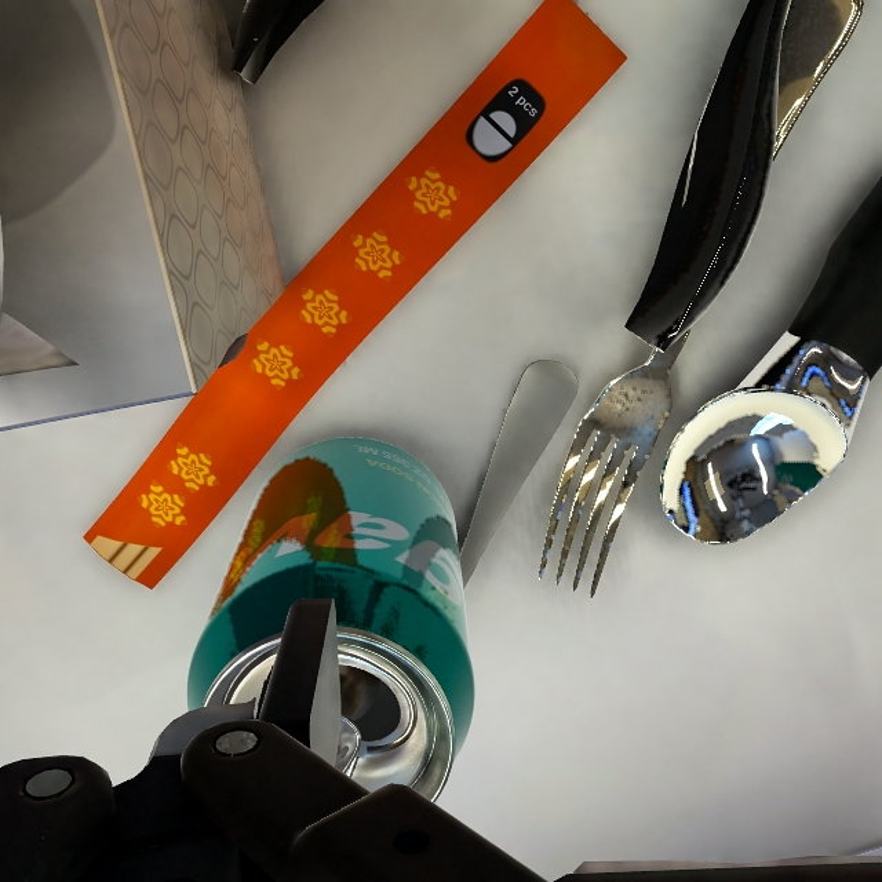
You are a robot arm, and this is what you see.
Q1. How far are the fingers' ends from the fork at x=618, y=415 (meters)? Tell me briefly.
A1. 0.155m from the fingertips.

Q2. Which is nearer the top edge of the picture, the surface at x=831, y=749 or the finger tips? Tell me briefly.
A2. The finger tips are closer to the top edge than the surface at x=831, y=749.

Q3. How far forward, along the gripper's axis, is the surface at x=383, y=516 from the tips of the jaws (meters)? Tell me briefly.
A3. About 0.085m, forward only.

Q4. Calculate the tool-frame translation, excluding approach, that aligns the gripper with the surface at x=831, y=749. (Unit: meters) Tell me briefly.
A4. Just 0.116m to the right and 0.130m down.

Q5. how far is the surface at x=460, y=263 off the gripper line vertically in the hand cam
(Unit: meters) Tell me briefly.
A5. Estimate: 0.042m up.

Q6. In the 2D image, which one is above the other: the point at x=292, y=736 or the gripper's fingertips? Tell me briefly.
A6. The gripper's fingertips appear above the point at x=292, y=736 in the 2D image.

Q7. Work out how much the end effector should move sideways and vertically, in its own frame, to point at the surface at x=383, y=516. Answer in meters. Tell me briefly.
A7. It's 0.039m to the left and 0.014m down.

